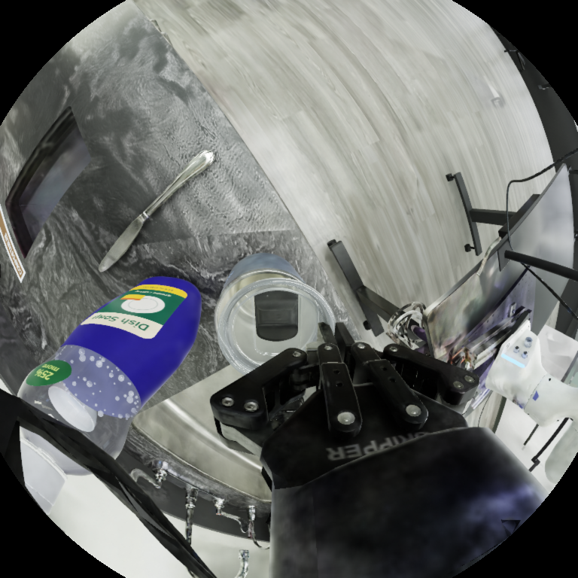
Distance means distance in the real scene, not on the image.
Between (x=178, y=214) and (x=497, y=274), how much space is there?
0.652 m

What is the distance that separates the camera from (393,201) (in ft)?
3.763

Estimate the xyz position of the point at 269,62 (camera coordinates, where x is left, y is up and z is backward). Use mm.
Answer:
(109, 1239, -811)

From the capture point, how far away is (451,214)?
4.007 ft

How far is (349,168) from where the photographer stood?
106.2 cm

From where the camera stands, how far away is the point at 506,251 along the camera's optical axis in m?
0.368

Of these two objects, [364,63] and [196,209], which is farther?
[364,63]

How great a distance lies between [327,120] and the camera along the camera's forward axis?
38.03 inches

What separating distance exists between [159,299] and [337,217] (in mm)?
1082

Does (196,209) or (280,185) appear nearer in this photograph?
(196,209)

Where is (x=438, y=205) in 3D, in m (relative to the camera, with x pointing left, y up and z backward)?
(-0.965, 0.542, -1.190)

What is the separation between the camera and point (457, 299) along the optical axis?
38.1 centimetres

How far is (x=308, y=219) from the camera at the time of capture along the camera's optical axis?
1.118 metres

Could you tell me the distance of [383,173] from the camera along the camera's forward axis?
3.581ft

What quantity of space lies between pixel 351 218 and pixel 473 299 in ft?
2.807

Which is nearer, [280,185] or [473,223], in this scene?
[280,185]

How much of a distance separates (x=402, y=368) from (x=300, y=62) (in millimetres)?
1496
